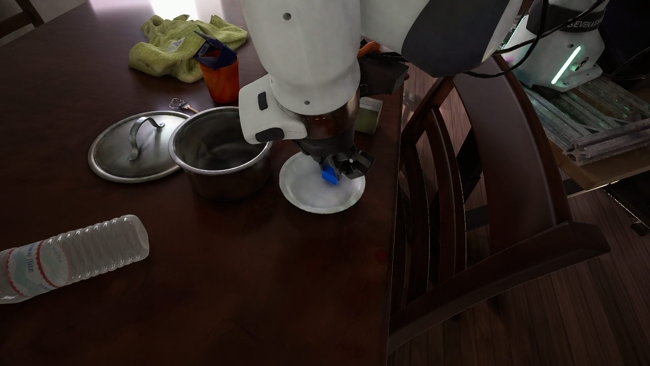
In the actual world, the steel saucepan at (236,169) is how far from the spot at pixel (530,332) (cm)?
122.6
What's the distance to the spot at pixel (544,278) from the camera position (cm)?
124.2
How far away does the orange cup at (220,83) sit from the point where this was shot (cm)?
61.6
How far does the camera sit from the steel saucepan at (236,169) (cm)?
43.0
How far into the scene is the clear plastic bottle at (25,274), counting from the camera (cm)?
34.7
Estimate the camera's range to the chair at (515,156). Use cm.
35.9
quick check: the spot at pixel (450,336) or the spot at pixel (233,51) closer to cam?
spot at pixel (233,51)
